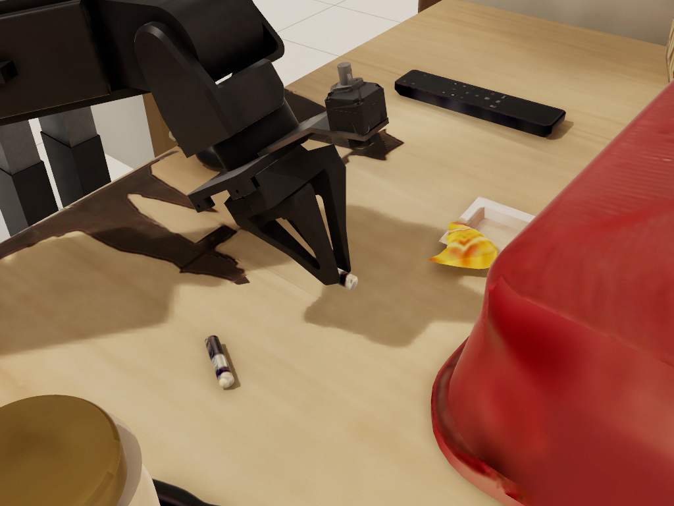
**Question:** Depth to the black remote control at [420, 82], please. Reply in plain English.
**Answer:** The black remote control at [420, 82] sits 32in from the camera.

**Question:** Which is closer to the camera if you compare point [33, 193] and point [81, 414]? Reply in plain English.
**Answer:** The nearer to the camera, of point [33, 193] and point [81, 414], is point [81, 414].

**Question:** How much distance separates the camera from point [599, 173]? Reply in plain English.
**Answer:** Along the camera's viewing axis, point [599, 173] is 17in out.

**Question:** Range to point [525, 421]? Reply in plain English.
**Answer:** The range from the camera to point [525, 421] is 16in.

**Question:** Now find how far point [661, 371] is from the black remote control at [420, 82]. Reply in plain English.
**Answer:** The estimated distance from point [661, 371] to the black remote control at [420, 82] is 21in.

